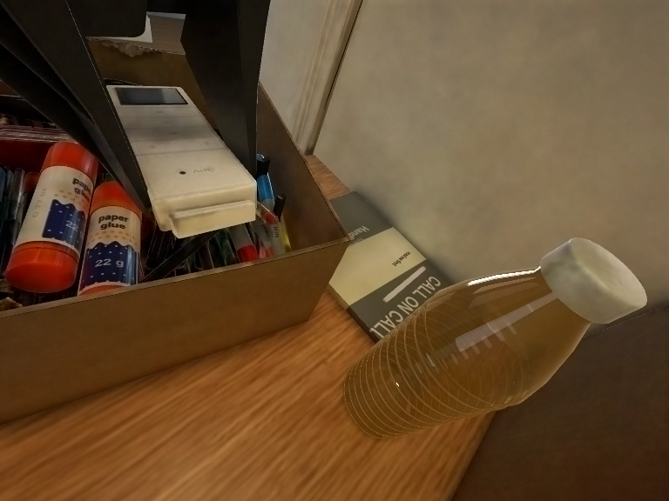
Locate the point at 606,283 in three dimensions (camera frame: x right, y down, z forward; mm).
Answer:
(85, 10, 91)

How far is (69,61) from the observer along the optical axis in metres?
0.08

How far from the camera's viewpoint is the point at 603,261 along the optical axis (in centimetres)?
10.0

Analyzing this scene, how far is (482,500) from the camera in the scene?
182 mm

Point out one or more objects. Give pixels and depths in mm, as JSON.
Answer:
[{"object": "amber plastic bottle", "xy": [488, 318], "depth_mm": 115}, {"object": "glue stick", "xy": [70, 190], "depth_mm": 173}]

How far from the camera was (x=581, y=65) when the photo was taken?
200mm

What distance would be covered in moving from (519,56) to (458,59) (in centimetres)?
4.7

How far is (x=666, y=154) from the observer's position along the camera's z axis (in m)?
0.19

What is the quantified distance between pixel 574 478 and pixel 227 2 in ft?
0.88

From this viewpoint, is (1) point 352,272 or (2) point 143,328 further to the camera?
(1) point 352,272

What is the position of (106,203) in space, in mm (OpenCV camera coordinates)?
(-137, -29, 177)

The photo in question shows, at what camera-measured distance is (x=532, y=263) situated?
0.27 meters

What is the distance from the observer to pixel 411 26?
26.5cm

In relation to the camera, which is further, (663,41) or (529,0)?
(529,0)

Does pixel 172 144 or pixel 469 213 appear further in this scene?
pixel 469 213

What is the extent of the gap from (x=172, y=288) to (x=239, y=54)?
0.10 meters

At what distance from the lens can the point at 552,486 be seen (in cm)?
15.4

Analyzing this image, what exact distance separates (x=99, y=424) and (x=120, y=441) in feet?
0.05
